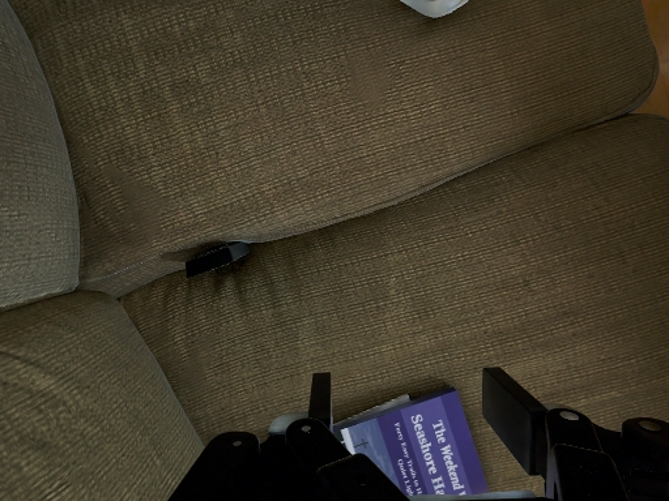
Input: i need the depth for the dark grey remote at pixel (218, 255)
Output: about 33.9 centimetres
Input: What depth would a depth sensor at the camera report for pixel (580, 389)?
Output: about 36.8 centimetres
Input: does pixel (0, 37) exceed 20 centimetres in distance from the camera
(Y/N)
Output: Y
